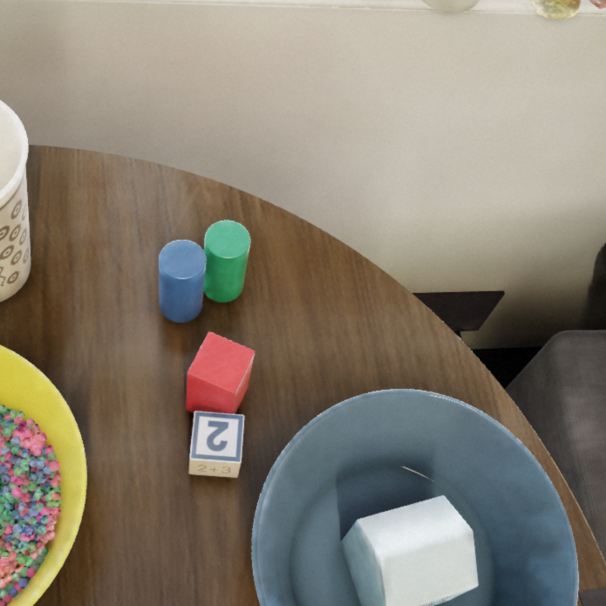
How far is the number block located at (219, 439) to the small colourful granules located at (9, 420)?
[A] 4.7 in
[B] 3.2 in
Answer:
[A] 4.7 in
If I'm looking through this camera, how far away is the spot at (368, 568)?
[A] 18.0 in
[B] 31.9 in
[C] 10.2 in
Answer:
[A] 18.0 in
How far is the house shaped box located at (389, 585) from me, looking through this camera?
[A] 31.4 in
[B] 17.1 in
[C] 9.4 in
Answer:
[B] 17.1 in
